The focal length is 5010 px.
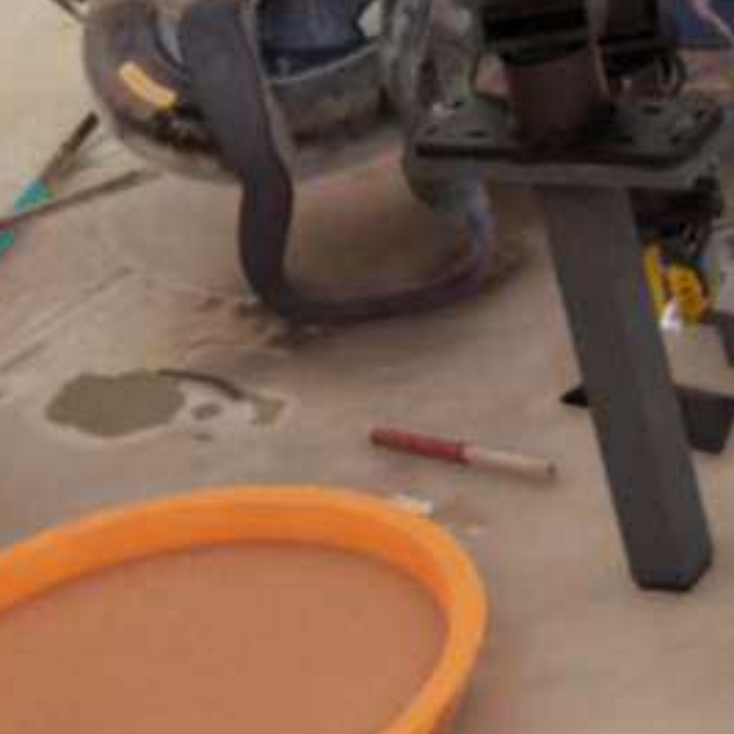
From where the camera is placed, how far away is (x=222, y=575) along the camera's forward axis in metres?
3.46

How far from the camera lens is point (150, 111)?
12.600ft

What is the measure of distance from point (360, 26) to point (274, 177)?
145 mm

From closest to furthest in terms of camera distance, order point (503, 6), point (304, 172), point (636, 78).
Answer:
point (503, 6), point (636, 78), point (304, 172)

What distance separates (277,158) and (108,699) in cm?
57.2

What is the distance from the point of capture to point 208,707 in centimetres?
331.6

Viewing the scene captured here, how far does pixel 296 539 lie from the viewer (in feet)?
11.43

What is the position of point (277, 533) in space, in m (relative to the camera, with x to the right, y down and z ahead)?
(-0.062, 0.116, 3.489)

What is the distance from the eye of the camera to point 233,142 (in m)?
3.78

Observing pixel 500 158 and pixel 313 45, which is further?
pixel 313 45

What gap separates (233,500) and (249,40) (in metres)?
0.48

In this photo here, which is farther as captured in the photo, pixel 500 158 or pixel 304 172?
pixel 304 172

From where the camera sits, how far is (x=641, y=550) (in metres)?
3.35

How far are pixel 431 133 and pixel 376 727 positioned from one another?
1.265 ft

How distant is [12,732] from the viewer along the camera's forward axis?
3.35 meters

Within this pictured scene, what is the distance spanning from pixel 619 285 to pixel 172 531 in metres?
0.44

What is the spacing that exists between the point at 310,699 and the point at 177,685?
0.346 feet

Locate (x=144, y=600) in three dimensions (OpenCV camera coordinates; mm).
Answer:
(-153, 161, 3460)

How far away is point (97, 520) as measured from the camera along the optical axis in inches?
138.50

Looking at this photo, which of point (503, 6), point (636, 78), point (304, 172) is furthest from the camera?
point (304, 172)

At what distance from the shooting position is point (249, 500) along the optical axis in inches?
137.40

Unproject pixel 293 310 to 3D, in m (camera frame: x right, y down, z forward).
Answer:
(-0.056, -0.043, 3.814)

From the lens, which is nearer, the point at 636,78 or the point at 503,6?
the point at 503,6
